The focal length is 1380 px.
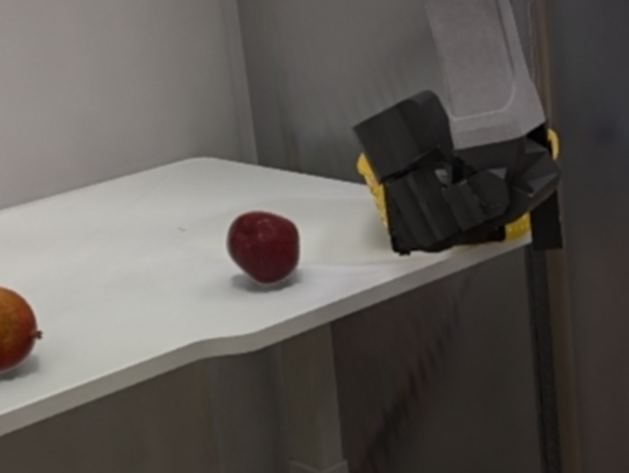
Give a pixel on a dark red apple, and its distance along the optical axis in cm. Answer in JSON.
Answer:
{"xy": [255, 244], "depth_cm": 127.5}

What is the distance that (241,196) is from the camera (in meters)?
1.646

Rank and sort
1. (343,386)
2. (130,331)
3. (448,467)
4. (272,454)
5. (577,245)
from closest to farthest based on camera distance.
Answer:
(130,331), (577,245), (448,467), (343,386), (272,454)

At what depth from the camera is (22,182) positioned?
1.717 meters

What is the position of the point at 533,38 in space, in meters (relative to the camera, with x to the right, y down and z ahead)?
(0.231, -0.209, 1.462)

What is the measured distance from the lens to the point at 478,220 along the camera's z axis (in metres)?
1.043

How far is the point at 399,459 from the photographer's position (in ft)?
6.145

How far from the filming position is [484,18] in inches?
40.01

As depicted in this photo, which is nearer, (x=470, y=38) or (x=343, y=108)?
(x=470, y=38)

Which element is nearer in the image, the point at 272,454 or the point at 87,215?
the point at 87,215

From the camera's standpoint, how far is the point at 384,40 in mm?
1660

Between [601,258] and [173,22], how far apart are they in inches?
25.76

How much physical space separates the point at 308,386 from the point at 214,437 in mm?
389

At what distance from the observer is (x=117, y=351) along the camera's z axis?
3.853ft

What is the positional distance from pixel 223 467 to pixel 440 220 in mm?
1020

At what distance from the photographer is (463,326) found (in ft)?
5.575

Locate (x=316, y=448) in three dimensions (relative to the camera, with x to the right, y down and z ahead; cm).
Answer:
(0.3, 25.5, 166.4)

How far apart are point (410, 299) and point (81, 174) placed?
45.2 centimetres
